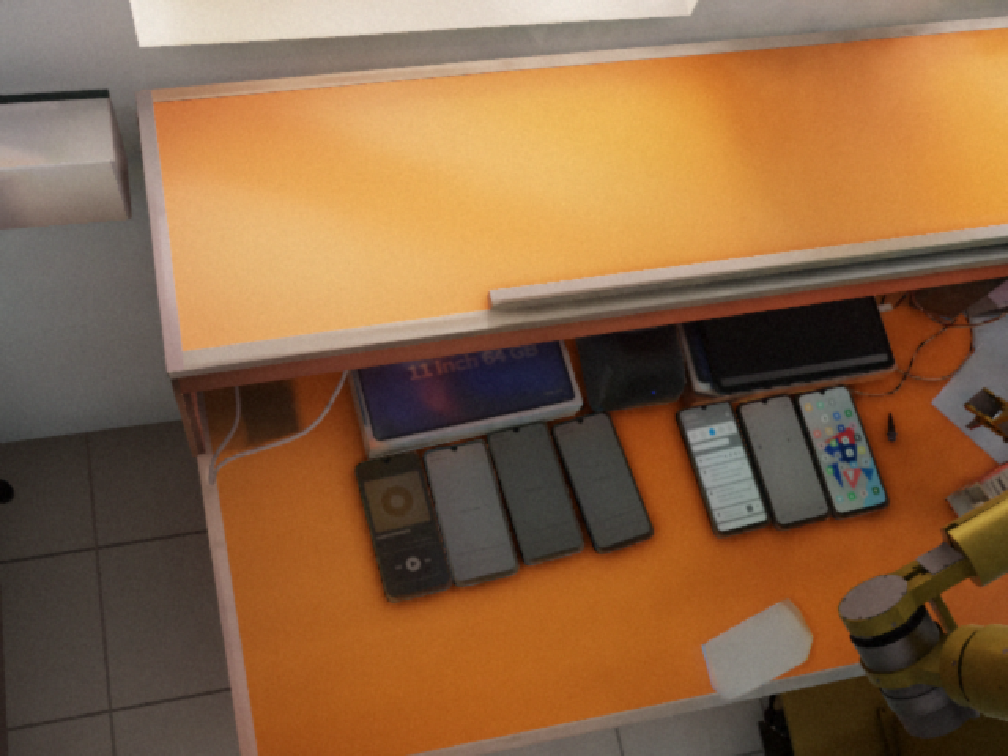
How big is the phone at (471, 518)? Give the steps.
Physical span ≈ 17.0 cm
Endpoints: (453, 445), (487, 581)
Span in the image = √((487 - 453)² + (581 - 445)²) = 140 px
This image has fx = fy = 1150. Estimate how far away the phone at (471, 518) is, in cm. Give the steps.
Distance from the camera = focal length · physical span / span in the image = 1150 · 17.0 / 140 = 139.6 cm
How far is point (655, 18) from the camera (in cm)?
126.8
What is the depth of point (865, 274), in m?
1.24
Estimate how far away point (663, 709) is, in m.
1.36
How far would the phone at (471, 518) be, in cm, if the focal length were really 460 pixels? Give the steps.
Distance from the camera = focal length · physical span / span in the image = 460 · 17.0 / 140 = 55.9 cm
